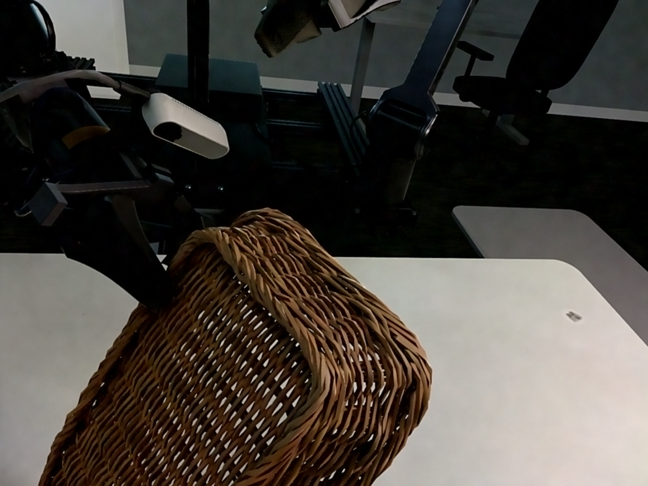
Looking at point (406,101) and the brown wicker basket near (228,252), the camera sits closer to the brown wicker basket near (228,252).
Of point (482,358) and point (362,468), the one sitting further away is point (482,358).
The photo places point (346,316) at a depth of 11.2 in.
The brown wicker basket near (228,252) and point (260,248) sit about 0.9 in from each other.
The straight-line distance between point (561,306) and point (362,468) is 24.8 in.
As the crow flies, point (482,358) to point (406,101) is 15.2 in.
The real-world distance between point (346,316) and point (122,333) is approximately 6.3 in.
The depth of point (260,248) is 12.2 in.
